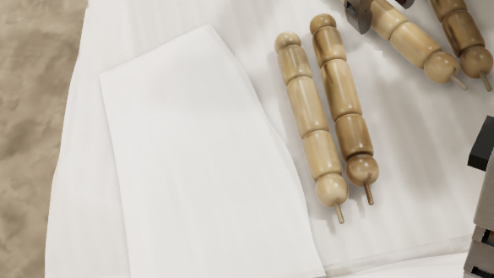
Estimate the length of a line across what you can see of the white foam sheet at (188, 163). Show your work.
Physical size ≈ 27.7 cm
Edges: (118, 176), (286, 146)
Size in the image = sqrt((286 - 118)^2 + (176 - 146)^2) = 171 px
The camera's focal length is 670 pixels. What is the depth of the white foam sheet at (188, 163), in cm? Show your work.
Distance = focal length * physical size / size in the image = 670 * 27.7 / 171 = 108.5 cm
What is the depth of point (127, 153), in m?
1.12
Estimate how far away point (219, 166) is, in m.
1.07
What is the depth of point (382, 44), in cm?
111.4
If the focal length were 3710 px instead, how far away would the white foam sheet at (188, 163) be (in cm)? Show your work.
Distance = focal length * physical size / size in the image = 3710 * 27.7 / 171 = 601.0 cm
